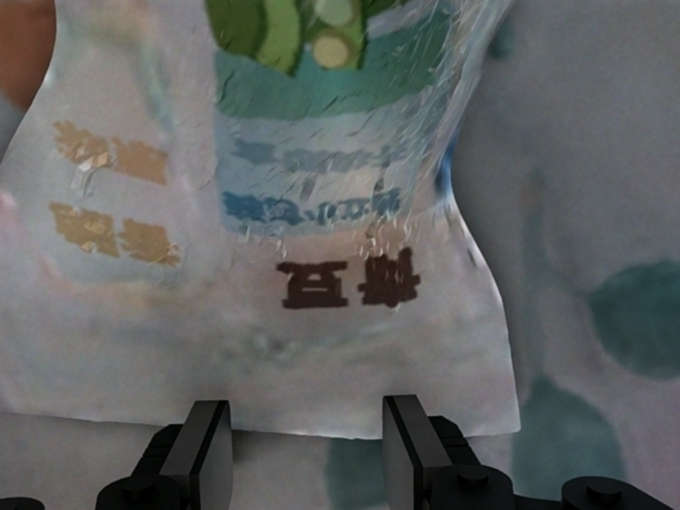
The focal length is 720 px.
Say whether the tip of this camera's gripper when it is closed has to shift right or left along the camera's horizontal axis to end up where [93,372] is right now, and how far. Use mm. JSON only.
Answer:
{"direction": "left", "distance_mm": 45}

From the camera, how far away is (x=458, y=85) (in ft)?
0.373

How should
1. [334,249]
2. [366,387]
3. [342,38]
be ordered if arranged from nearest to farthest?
[342,38]
[334,249]
[366,387]

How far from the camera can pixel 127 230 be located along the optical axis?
13.1 centimetres

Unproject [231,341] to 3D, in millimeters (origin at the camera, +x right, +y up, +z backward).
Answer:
(-22, -17, -143)

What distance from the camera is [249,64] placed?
106mm

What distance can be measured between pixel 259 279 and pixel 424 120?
0.140 feet

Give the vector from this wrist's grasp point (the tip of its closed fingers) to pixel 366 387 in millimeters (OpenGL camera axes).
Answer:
(12, 13, -3)

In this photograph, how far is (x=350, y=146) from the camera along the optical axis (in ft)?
0.370

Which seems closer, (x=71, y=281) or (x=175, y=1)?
(x=175, y=1)

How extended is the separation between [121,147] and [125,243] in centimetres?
1.9

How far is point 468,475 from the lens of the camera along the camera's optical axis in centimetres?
10.8

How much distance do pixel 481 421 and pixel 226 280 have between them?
67 mm

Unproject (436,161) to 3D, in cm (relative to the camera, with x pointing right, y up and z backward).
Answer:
(1.7, 1.6, -12.5)

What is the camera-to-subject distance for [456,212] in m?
0.136

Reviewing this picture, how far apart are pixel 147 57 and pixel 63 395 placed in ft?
0.258

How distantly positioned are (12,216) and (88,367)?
35 millimetres

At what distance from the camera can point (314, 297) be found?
0.137 metres

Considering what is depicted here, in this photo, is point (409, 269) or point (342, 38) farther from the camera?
point (409, 269)

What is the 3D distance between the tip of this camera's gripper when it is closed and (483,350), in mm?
43

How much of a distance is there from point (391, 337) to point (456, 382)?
0.020 m

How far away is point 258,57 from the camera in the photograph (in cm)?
10.5

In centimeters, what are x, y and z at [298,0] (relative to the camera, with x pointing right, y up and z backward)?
(-0.6, 3.5, -9.9)

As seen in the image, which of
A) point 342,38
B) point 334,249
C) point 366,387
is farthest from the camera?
point 366,387

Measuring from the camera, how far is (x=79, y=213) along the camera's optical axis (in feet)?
0.431

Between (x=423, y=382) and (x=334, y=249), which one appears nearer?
(x=334, y=249)
